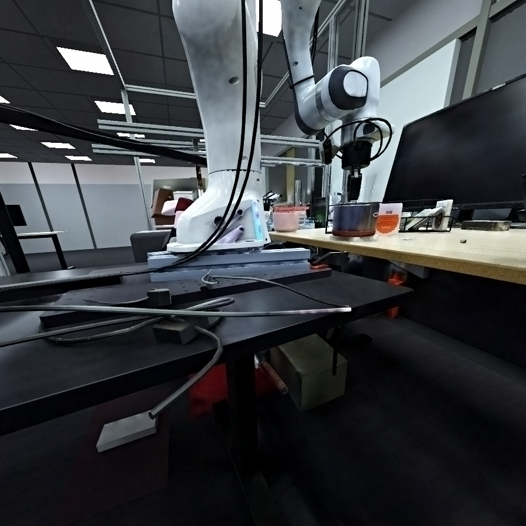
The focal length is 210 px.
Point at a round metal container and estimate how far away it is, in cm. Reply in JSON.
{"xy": [358, 217], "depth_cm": 55.0}
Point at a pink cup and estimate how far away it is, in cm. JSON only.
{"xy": [284, 222], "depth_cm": 97.5}
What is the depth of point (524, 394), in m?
0.988
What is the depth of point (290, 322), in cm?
24.4
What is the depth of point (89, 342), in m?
0.215
